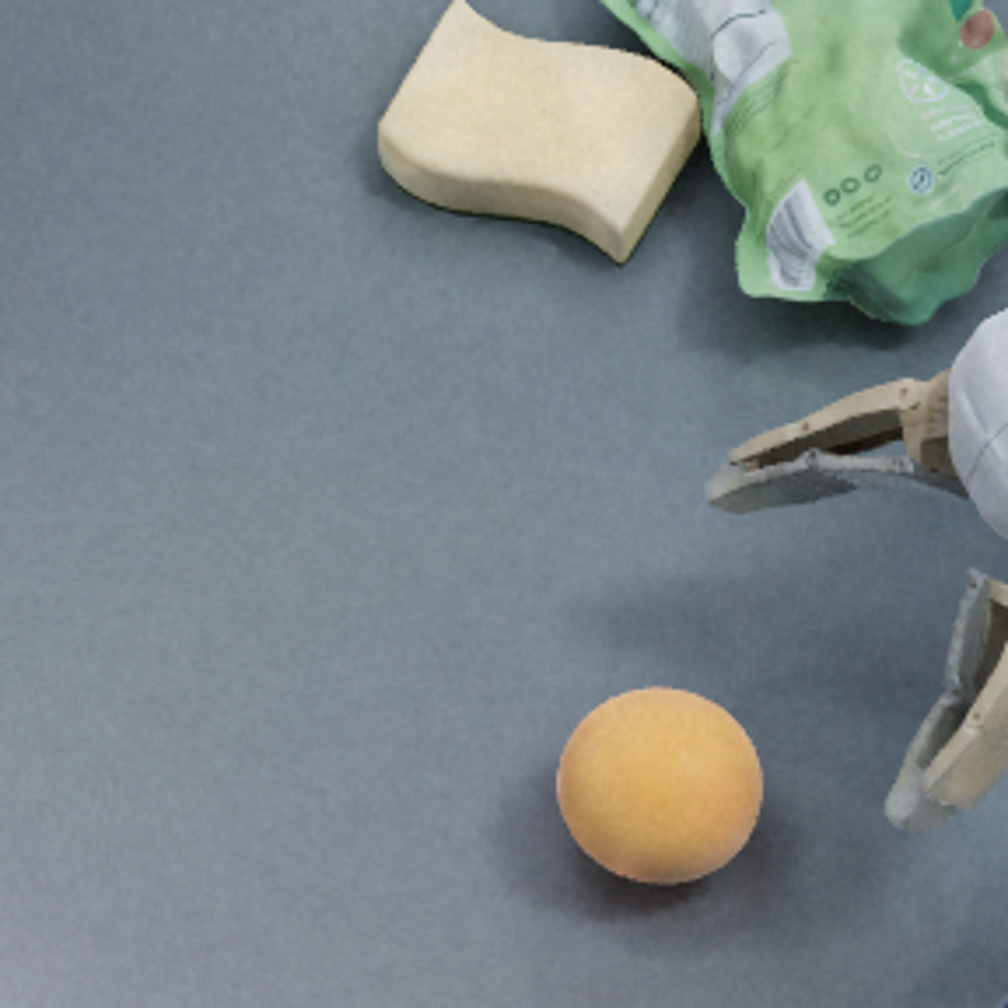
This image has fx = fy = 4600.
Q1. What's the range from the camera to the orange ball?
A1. 154cm

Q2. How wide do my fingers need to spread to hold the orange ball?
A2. 7cm

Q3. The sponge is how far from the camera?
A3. 172cm

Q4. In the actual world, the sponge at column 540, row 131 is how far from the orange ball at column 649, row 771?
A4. 29cm

